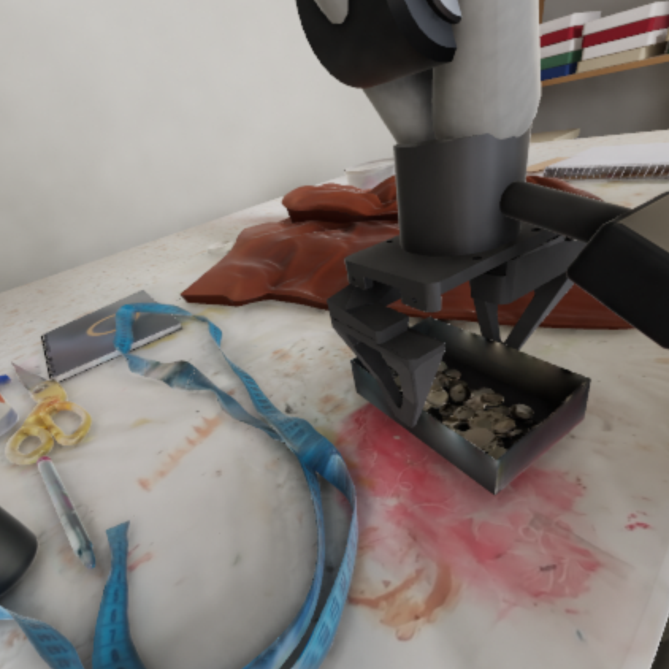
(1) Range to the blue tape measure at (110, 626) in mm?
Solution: 157 millimetres.
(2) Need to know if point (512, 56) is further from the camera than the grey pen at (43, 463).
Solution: Nope.
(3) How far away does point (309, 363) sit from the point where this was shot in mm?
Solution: 350 millimetres.
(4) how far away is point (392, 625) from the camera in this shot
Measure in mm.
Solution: 149 millimetres.
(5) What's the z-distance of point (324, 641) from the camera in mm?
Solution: 139 millimetres.
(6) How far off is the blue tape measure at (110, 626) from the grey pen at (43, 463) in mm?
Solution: 169 millimetres.
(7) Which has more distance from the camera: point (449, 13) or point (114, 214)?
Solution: Point (114, 214).
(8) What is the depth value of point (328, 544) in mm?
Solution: 186 millimetres.
